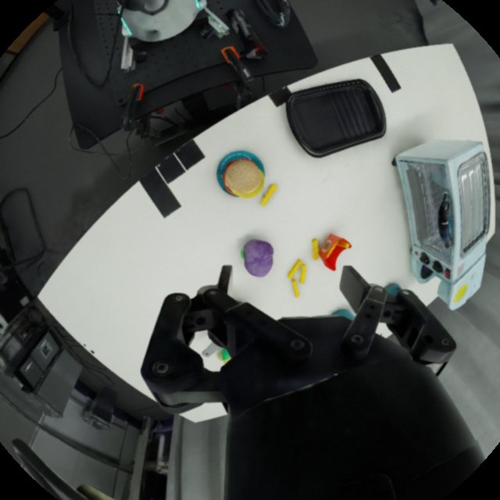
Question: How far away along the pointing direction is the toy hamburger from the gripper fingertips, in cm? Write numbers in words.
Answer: Twenty-five centimetres.

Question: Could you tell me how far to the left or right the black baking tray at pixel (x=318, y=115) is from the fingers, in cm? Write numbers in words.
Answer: Thirteen centimetres right.

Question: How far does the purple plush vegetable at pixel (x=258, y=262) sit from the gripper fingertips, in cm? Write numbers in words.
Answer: Twenty-eight centimetres.

